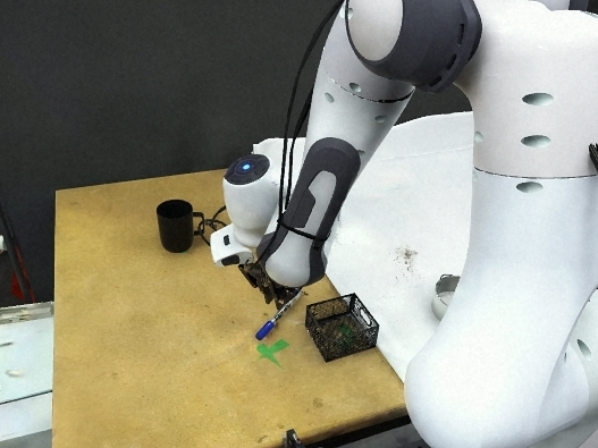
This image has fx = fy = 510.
> From the camera, how far is pixel (190, 153) in cm?
about 150.8 cm
> In this picture, how far from the camera is pixel (115, 356) in cm?
about 93.9 cm
> So how far away from us is the black cup @ (170, 231) in this picture in cm?
about 115.2 cm
> Find the depth of the black mesh basket @ (309, 314). I need it in cm.
about 99.8 cm
> camera distance: pixel (114, 210) less than pixel (481, 109)?
no
> Which object lies further away from the lens, pixel (559, 352) or pixel (249, 231)?
pixel (249, 231)
